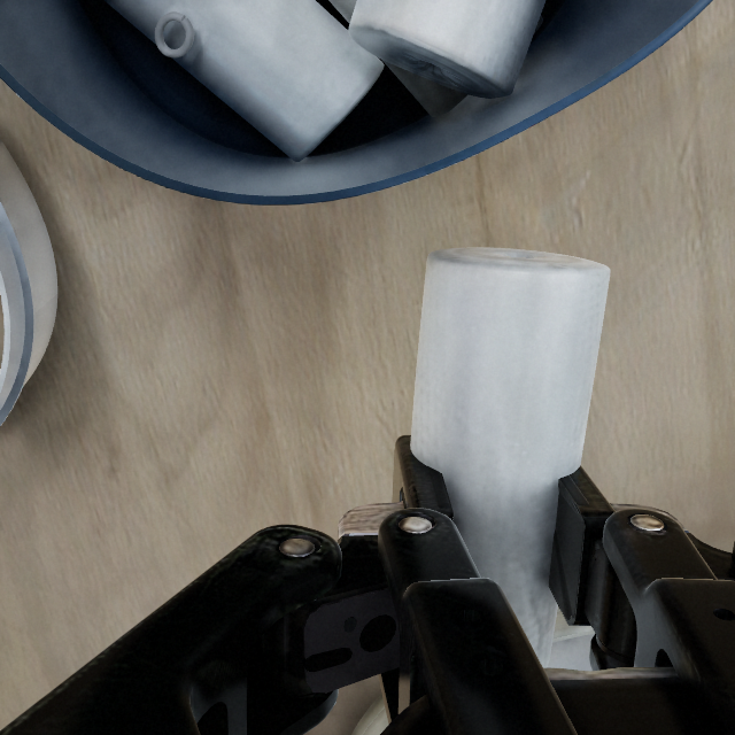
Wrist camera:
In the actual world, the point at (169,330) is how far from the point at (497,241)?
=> 9.2 centimeters
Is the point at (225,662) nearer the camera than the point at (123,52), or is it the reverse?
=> The point at (225,662)
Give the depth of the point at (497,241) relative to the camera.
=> 22.2 centimeters
